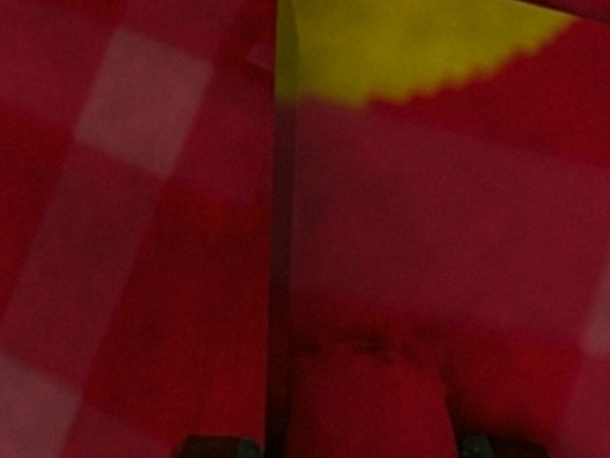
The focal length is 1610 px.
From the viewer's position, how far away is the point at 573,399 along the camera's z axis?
11.9 centimetres

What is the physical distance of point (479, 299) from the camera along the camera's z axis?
0.115 meters

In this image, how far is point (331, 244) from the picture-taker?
0.368 ft

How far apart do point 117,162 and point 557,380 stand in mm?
79

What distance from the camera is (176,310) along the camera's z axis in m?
0.178

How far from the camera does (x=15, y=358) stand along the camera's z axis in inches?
7.36

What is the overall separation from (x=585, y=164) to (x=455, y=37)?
13mm

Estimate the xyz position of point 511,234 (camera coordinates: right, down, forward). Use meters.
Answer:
(0.015, 0.000, 0.114)

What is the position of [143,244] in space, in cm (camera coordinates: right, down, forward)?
(-1.8, 0.2, 18.1)

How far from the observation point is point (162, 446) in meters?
0.177

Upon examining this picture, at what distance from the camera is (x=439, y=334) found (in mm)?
115

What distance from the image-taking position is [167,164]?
0.181 meters

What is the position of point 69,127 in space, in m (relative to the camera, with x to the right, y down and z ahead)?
(-0.027, -0.012, 0.187)

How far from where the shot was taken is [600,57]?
113 mm
